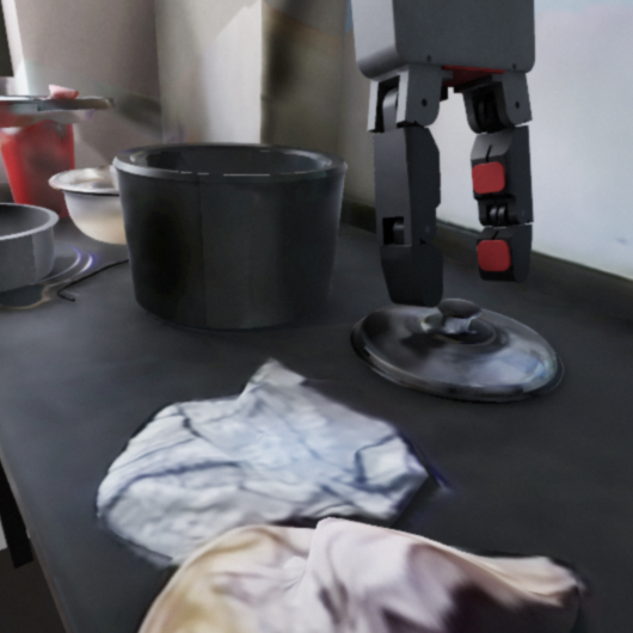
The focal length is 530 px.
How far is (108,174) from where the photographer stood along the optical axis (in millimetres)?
844

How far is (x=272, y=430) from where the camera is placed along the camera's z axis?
1.241ft

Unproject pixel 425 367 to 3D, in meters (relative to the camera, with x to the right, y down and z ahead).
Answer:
(0.092, 0.043, 0.452)

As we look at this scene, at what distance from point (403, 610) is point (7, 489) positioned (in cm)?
109.4

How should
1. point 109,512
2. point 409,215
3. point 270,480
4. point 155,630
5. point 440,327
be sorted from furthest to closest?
1. point 440,327
2. point 409,215
3. point 270,480
4. point 109,512
5. point 155,630

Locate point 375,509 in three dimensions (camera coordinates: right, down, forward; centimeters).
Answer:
(3.5, 11.3, 31.2)

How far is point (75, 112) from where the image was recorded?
2.700ft

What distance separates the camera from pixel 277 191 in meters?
0.47

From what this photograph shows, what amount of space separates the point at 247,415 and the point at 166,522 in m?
0.12

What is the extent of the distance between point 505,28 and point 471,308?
24.0 cm

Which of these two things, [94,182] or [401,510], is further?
[94,182]

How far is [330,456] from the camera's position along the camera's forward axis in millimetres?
356

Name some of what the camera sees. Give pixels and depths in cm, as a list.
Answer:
- black pot [222,240]: 47.5 cm
- round pot lid [406,340]: 48.7 cm
- dish cloth [358,474]: 34.2 cm

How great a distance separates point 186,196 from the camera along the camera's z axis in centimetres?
45.9

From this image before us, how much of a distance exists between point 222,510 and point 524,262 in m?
0.37

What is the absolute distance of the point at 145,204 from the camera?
0.48 m

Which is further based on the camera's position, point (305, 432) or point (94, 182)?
point (94, 182)

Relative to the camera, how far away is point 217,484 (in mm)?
318
